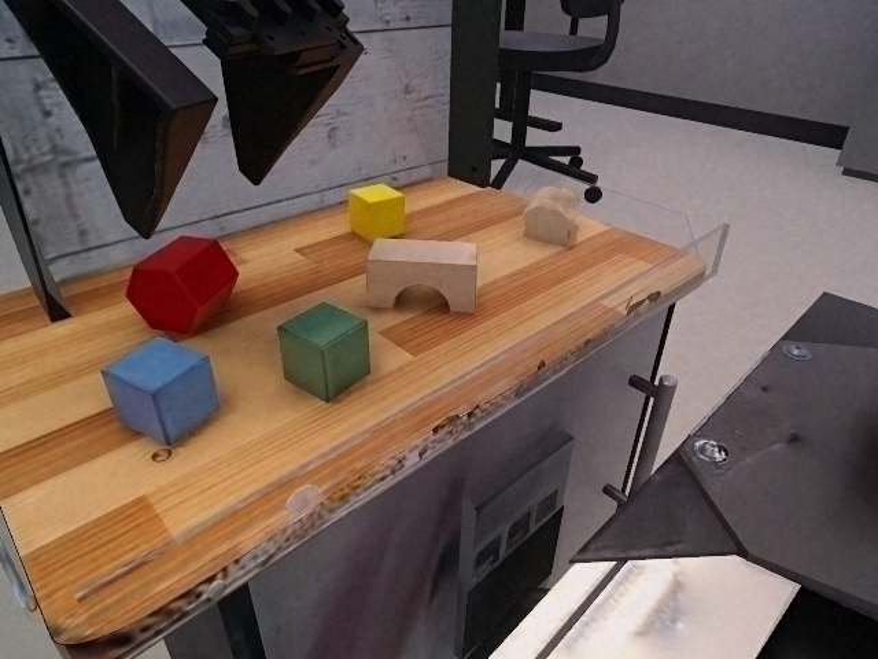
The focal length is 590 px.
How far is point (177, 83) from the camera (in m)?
0.187
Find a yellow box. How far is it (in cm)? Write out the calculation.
Position in the image: (384, 206)
Edge pixels: (350, 213), (404, 213)
Size in the image = 404 − 350 = 54 px
True size ≈ 3.9 cm
Depth = focal length × true size / size in the image = 590 × 3.9 / 54 = 42.6 cm
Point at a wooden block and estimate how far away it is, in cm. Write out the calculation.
Position in the image: (454, 284)
Edge pixels: (366, 272), (477, 278)
Size in the image = √((477 − 366)² + (278 − 272)²) = 111 px
True size ≈ 6.0 cm
Depth = focal length × true size / size in the image = 590 × 6.0 / 111 = 31.9 cm
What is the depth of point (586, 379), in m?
0.372
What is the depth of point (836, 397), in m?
0.192
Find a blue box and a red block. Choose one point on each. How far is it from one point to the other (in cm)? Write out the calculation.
Blue box: pixel (166, 407), depth ≈ 22.9 cm
Red block: pixel (170, 293), depth ≈ 29.3 cm
Offset across the image ≈ 5.5 cm
Depth offset = 29.3 − 22.9 = 6.4 cm
Distance = √(offset across the image² + depth offset²) = √(5.5² + 6.4²) = 8.4 cm
